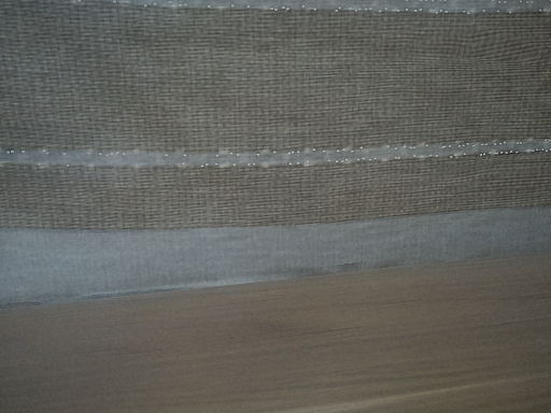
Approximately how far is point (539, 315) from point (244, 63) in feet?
0.866

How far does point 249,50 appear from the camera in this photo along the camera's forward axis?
1.458ft

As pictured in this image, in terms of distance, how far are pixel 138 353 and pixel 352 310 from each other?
0.488ft

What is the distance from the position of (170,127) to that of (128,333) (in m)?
0.143

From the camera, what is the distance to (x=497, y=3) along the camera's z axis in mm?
472

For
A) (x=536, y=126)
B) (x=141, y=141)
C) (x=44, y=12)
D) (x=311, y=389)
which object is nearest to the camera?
(x=311, y=389)

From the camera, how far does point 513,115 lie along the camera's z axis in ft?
1.648

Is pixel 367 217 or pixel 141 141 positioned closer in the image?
pixel 141 141

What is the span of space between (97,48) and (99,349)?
0.638ft

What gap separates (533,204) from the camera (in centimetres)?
53.1

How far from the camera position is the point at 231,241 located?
48.5 cm

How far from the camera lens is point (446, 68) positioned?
18.86 inches

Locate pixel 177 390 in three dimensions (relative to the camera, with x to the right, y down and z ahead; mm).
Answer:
(-55, 103, 361)

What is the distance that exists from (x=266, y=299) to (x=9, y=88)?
0.743 feet

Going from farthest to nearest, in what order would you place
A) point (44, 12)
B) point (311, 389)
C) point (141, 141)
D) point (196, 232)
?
1. point (196, 232)
2. point (141, 141)
3. point (44, 12)
4. point (311, 389)

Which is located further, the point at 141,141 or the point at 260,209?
the point at 260,209

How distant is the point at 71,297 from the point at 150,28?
202 millimetres

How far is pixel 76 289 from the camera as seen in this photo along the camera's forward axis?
1.547 feet

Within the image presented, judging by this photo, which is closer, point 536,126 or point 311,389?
point 311,389

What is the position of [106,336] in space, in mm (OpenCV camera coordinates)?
(-111, 85, 424)

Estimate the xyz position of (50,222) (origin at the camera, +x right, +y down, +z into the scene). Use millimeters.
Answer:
(-158, 11, 453)

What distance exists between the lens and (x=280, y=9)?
440mm

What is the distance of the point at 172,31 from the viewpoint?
0.430 metres
